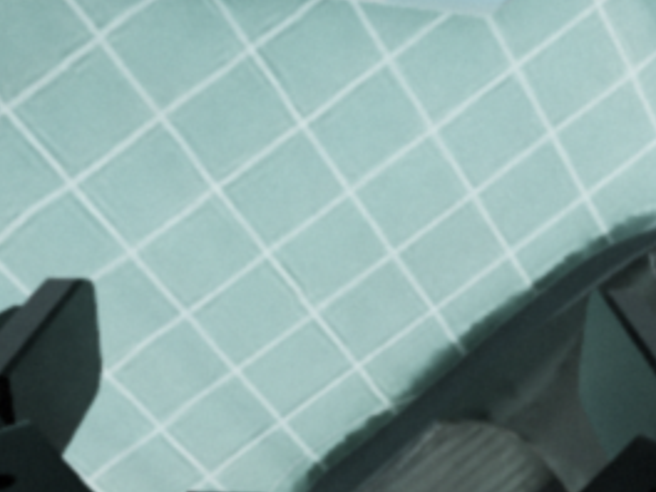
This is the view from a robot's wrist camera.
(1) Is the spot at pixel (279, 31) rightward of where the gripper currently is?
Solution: No
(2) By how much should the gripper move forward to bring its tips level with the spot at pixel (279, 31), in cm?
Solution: 23 centimeters
